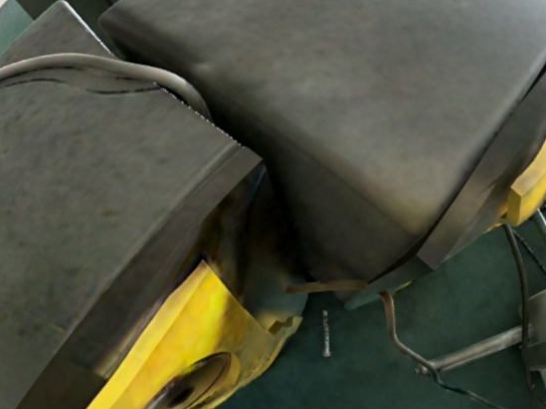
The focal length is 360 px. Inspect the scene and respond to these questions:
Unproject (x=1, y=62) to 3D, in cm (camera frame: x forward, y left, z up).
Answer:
(8.9, 8.8, 5.1)

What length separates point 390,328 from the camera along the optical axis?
0.128 m

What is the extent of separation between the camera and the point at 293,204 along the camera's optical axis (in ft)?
0.337

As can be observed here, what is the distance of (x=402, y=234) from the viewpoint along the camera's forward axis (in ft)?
0.195

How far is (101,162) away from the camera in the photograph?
67 millimetres

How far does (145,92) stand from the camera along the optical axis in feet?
0.235

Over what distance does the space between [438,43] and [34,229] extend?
95 millimetres

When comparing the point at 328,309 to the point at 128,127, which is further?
the point at 328,309

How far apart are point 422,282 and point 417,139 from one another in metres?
0.175

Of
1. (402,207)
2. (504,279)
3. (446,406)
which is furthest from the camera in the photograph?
(504,279)

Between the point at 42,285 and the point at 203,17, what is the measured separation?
69 mm

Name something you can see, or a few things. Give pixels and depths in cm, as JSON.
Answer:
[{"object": "dark grey box", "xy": [21, 245], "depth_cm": 6.4}]

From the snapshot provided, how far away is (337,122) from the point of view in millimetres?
64

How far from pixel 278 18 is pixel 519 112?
0.056 metres

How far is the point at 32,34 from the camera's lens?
9.1 cm

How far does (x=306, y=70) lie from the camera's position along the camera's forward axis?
6.9cm

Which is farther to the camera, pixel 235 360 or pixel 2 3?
pixel 2 3

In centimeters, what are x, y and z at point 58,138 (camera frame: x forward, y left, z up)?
(7.2, 4.9, 1.7)
